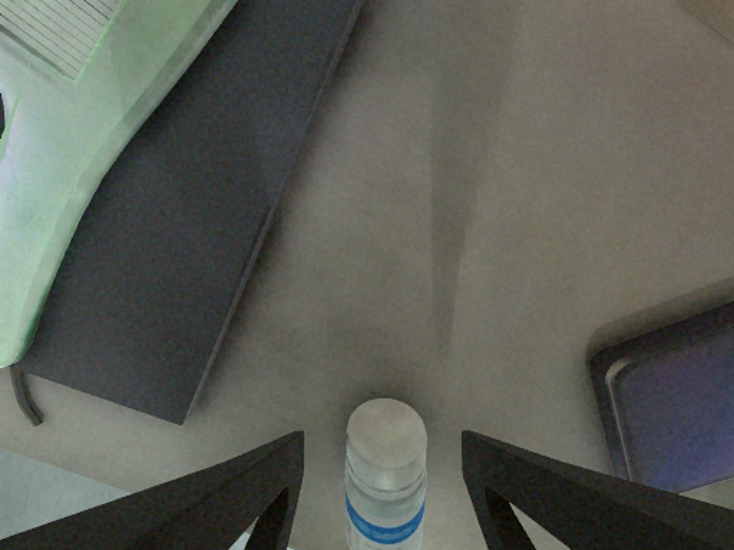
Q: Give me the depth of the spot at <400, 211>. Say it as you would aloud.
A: eight centimetres
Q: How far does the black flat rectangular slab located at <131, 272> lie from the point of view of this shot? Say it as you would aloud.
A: seven centimetres
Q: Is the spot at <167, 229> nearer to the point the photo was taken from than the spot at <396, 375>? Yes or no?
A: yes
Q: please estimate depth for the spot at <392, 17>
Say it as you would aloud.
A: six centimetres
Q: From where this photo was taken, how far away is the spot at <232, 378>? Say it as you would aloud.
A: nine centimetres
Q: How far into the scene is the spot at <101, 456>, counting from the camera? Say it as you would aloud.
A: ten centimetres
